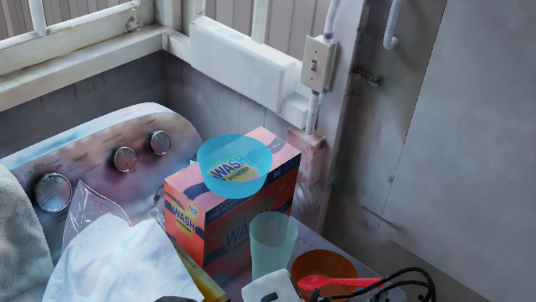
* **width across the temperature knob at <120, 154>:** 50 millimeters.
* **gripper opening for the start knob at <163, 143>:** 52 millimeters.
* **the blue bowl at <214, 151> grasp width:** 114 millimeters.
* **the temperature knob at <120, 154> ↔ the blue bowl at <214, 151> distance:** 246 millimeters.
